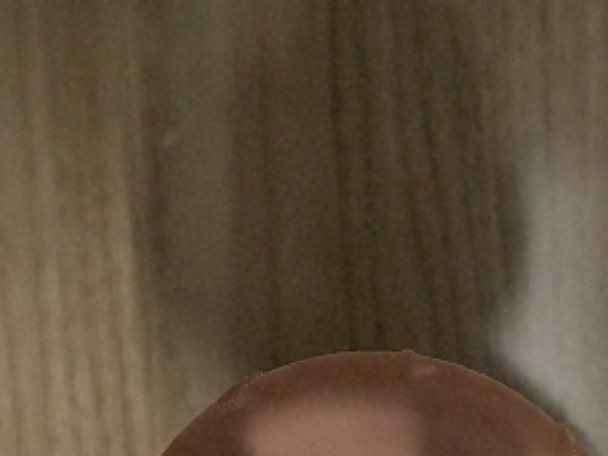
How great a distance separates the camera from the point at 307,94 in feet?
0.69

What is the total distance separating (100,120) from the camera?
0.22 m

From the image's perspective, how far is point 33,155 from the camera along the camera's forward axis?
220 mm

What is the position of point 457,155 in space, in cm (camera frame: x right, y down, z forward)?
(3.4, -1.6, 21.1)

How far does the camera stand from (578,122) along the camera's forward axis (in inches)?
8.17

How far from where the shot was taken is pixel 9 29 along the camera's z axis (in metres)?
0.21

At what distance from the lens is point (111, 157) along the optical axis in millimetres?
218

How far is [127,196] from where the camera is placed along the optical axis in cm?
22.0

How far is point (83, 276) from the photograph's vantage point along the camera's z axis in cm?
22.4

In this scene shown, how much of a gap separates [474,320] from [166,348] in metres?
0.07

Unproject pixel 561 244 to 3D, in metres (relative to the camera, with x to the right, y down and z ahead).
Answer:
(0.058, 0.004, 0.213)

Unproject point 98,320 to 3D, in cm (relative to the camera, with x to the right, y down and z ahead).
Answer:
(-4.6, 2.1, 22.6)

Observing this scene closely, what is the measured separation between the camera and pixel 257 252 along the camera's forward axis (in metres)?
0.22

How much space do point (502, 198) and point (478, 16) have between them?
0.04m
